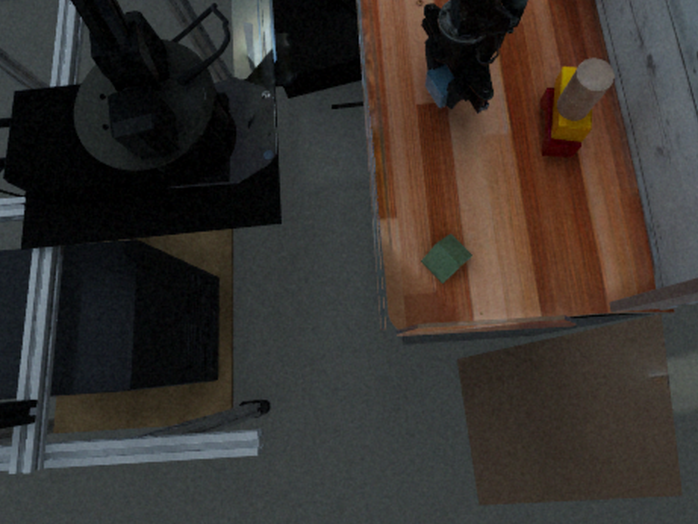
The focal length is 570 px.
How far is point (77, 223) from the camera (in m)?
0.543
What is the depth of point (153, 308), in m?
0.650
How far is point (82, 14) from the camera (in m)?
0.341
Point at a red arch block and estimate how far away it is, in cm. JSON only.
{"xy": [570, 152], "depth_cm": 53.6}
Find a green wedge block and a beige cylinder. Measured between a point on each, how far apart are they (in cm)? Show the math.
Green wedge block: at (438, 256), depth ≈ 51.8 cm
Beige cylinder: at (582, 90), depth ≈ 45.0 cm
Gap across the image ≈ 17.6 cm
Depth gap = 51.8 − 45.0 = 6.8 cm
Straight-line distance = √(gap across the image² + depth gap²) = √(17.6² + 6.8²) = 18.9 cm
